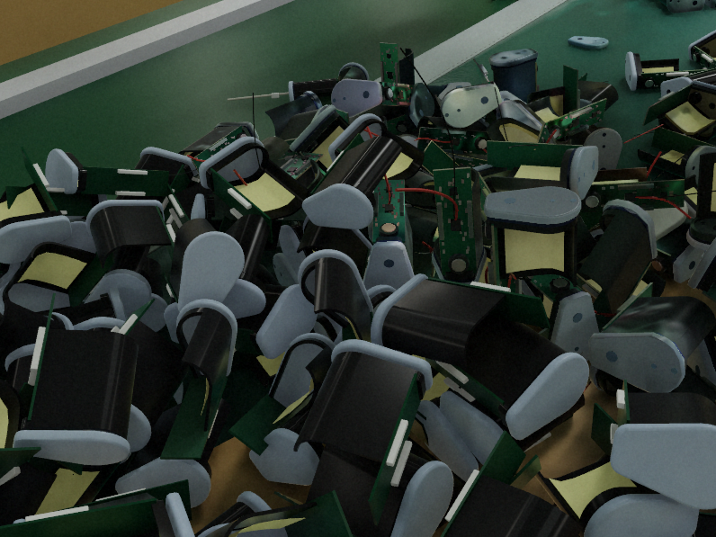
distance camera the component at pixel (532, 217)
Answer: 30.0 cm
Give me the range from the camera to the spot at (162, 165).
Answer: 47.8 cm
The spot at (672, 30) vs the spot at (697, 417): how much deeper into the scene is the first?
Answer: 48.4 cm
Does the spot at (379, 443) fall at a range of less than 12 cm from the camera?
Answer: no
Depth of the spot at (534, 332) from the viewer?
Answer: 29.0 cm
